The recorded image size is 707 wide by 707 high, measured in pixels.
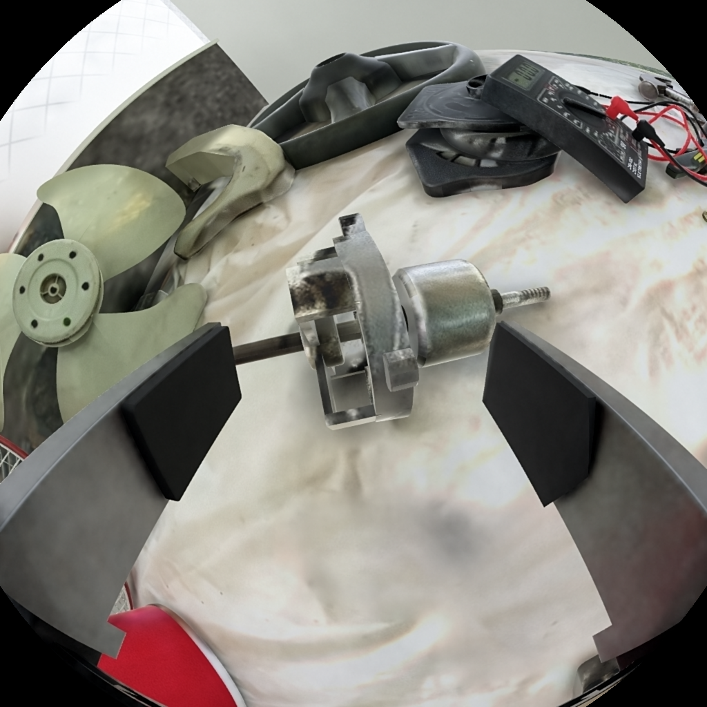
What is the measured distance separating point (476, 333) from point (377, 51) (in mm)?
603

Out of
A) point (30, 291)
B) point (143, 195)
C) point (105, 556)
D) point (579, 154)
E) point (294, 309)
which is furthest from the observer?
point (143, 195)

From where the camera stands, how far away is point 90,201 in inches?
8.42

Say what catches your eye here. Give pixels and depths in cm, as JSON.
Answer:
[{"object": "metal motor rotor", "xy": [389, 322], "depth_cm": 8.3}, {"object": "curved cream component", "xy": [249, 152], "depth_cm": 27.2}, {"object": "black multimeter", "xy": [509, 84], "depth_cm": 10.6}, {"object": "black spoked wheel", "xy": [357, 91], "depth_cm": 25.2}]

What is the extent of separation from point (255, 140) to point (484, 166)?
0.273 metres

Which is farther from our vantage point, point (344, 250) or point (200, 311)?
point (200, 311)

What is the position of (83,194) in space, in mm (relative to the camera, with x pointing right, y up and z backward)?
(-328, 194, -207)

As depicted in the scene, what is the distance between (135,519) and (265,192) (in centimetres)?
31.1

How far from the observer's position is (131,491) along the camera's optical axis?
0.035 m

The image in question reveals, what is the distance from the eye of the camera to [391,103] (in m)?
0.211

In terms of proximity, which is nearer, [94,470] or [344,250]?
[94,470]

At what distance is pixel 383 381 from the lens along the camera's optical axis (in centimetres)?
8.8

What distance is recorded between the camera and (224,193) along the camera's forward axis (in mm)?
275

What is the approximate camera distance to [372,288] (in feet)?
0.274

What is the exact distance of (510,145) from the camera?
0.450 feet

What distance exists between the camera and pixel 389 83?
270mm

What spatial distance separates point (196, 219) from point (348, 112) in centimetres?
21.3

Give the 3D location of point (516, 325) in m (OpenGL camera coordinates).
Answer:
(0.042, 0.007, -0.067)
